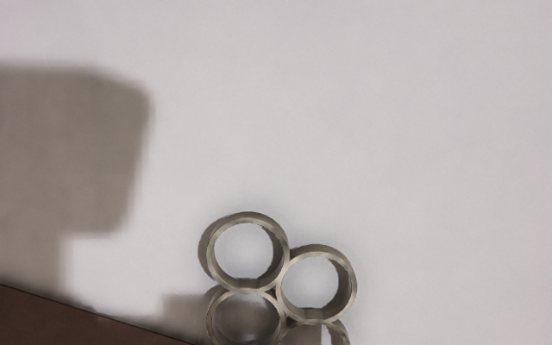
In the actual world, pixel <194, 6> is how far from pixel <260, 316>? Answer in centimeters.
9.1 centimetres

Of the two, pixel <194, 6> and pixel <260, 316>, which one is farther back?
Pixel <260, 316>

What distance separates pixel <365, 235> from the camera? Answer in centimeters.
13.3 centimetres

Distance of pixel <365, 235> relative to pixel <178, 233>? Answer in centimeters.
5.4 centimetres

Compute the depth of pixel <335, 335> in camera coordinates. Answer in centimeters.
14.3 centimetres

What is the distance between the camera and pixel <178, 233>? Answer in centimeters.
13.4 centimetres

